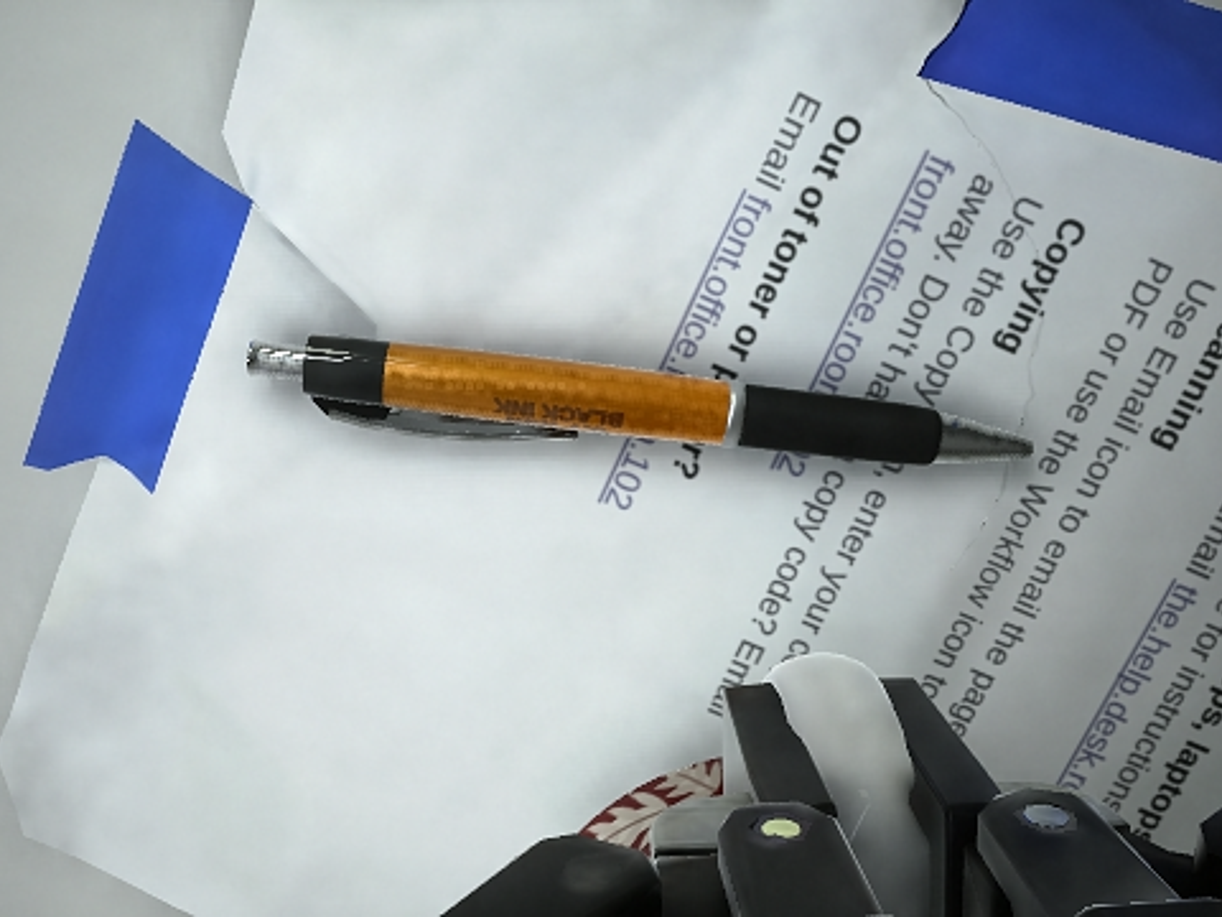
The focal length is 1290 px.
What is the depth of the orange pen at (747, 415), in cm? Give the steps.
Physical span ≈ 11.6 cm
Edges: (384, 373), (1033, 449)
Apparent span = √((1033 - 384)² + (449 - 373)²) = 653 px
Distance from the camera = focal length · physical span / apparent span = 1290 · 11.6 / 653 = 22.9 cm
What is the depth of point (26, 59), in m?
0.22
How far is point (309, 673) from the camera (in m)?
0.25
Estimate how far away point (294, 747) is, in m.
0.25
